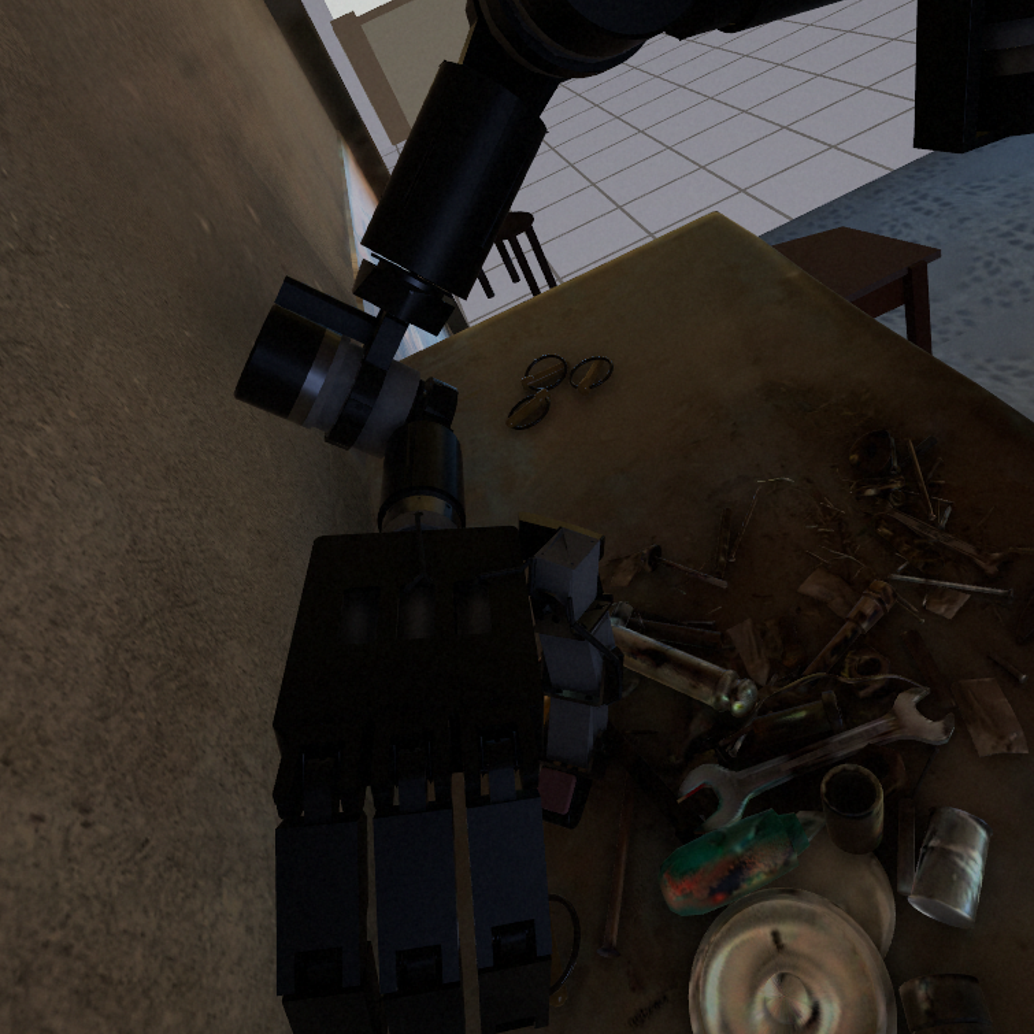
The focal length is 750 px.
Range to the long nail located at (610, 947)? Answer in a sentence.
Seen from the camera, the long nail located at (610, 947) lies at a depth of 377 mm.
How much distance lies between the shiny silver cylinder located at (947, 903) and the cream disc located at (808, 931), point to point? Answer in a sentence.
Going straight from the shiny silver cylinder located at (947, 903) to the cream disc located at (808, 931) covers 65 mm.
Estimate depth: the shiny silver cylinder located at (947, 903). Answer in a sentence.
The camera's distance to the shiny silver cylinder located at (947, 903) comes out to 327 mm.
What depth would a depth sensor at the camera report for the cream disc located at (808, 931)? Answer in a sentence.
The distance between the lens and the cream disc located at (808, 931) is 350 mm.
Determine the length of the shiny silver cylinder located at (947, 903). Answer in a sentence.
At its longest, the shiny silver cylinder located at (947, 903) measures roughly 50 mm.
